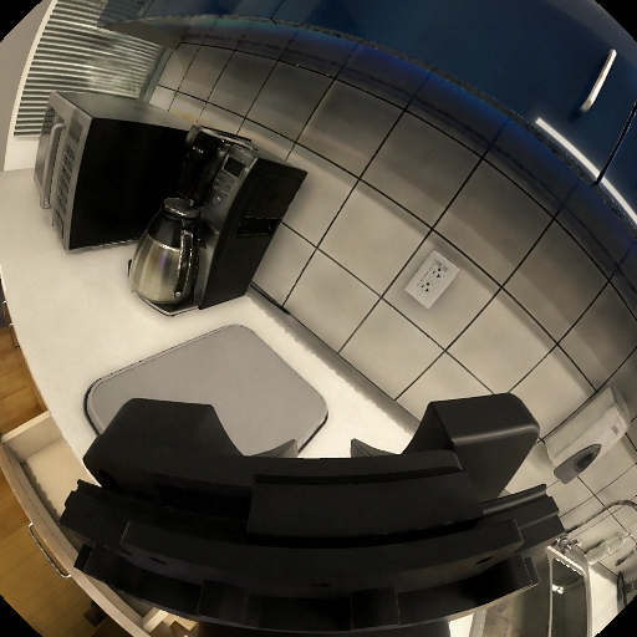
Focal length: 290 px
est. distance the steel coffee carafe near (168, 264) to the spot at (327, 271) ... 38.0 centimetres.
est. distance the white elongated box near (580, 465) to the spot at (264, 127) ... 121.5 centimetres.
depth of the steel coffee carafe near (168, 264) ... 50.8 centimetres.
